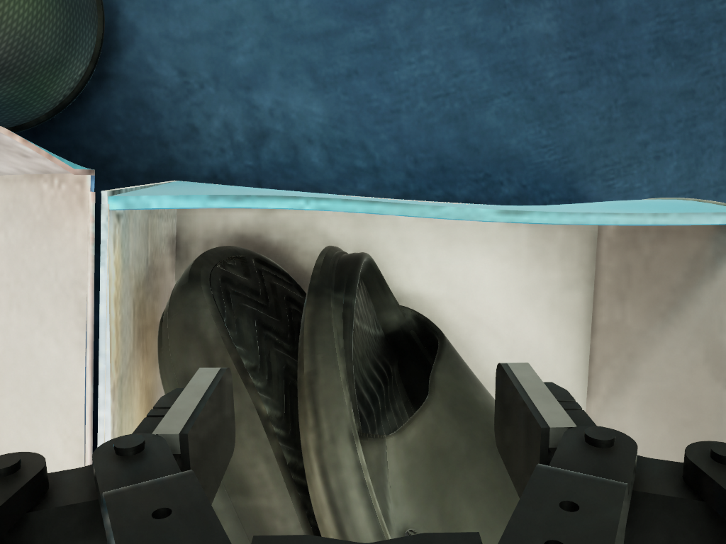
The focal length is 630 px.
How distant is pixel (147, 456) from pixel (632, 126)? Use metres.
0.266 m
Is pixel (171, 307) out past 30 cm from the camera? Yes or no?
no
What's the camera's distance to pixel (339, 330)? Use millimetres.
199 mm
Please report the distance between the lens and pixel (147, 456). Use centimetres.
10.4 cm
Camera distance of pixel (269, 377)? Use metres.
0.203 m
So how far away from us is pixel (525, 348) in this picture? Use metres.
0.291 m
